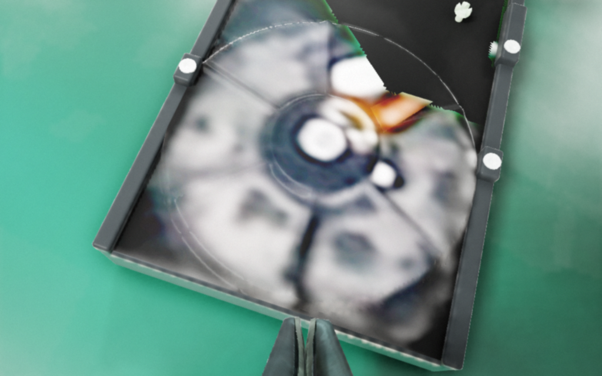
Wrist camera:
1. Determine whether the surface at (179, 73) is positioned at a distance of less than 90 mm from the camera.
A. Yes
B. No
B. No
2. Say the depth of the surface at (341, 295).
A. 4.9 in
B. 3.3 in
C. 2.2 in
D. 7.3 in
A. 4.9 in
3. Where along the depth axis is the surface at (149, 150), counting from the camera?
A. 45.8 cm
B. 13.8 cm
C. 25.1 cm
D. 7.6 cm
B. 13.8 cm
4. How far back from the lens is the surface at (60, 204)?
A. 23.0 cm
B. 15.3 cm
B. 15.3 cm
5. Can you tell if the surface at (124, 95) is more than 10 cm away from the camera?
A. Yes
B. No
A. Yes
